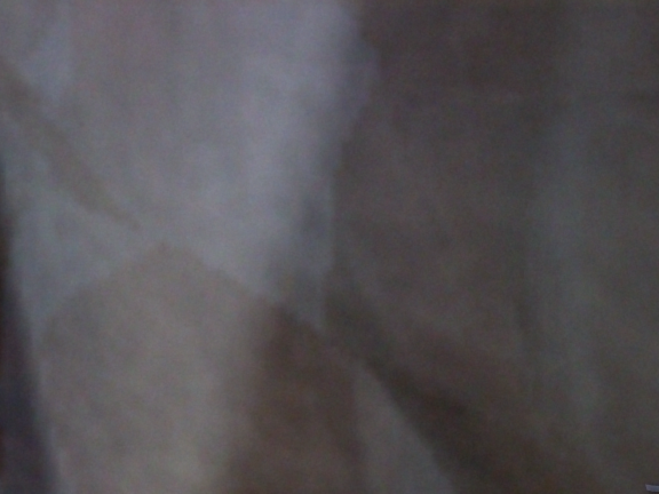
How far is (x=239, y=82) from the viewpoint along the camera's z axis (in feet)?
1.17

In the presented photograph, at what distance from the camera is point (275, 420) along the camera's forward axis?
40.9cm

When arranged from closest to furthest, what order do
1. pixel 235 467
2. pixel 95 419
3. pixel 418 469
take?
pixel 418 469, pixel 235 467, pixel 95 419

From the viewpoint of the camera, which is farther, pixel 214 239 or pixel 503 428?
pixel 214 239

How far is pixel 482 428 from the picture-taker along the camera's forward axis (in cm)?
36.6

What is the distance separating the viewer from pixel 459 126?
329 millimetres

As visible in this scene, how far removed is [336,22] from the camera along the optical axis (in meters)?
0.34

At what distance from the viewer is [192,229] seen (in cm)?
38.9

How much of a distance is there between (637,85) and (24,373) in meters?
0.29

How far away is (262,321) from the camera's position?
39.1 centimetres

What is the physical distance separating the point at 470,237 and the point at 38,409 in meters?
0.23

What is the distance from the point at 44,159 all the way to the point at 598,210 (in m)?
0.20

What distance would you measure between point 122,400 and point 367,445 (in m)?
0.11

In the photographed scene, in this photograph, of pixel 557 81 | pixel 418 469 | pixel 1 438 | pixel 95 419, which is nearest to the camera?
pixel 557 81

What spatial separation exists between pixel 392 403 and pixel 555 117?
4.62 inches

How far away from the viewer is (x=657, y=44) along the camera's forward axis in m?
0.30

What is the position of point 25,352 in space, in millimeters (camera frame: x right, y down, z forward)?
(-125, 44, 464)

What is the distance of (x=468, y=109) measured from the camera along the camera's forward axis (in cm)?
32.6

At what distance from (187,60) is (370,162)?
0.07m

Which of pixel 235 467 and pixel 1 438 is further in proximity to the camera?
pixel 1 438

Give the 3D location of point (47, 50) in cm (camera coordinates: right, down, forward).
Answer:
(-9.7, -6.8, 38.9)

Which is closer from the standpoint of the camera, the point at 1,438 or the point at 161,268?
the point at 161,268

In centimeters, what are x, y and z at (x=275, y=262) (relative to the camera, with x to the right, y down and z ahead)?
(-1.8, 0.5, 37.8)
